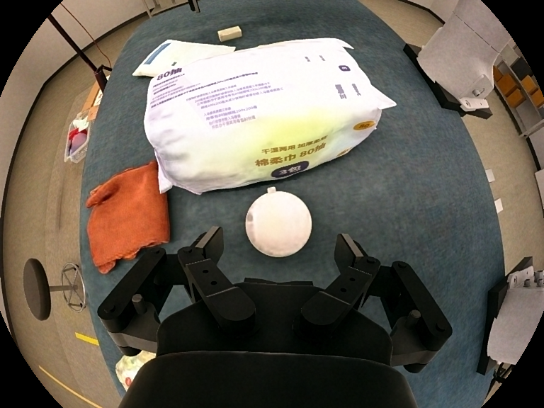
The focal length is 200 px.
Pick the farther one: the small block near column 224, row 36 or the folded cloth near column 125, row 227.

Looks like the small block.

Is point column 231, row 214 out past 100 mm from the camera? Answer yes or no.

Yes

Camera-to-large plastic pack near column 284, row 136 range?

I'd estimate 135 mm.

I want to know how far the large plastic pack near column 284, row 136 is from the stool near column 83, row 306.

Looks like 1372 mm.

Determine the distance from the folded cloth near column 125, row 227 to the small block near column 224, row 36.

Straight line: 355 mm.

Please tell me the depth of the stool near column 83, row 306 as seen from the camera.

It's about 679 mm away.

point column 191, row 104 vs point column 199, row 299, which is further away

Point column 191, row 104 is more distant.

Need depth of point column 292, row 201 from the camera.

Depth: 159 mm.

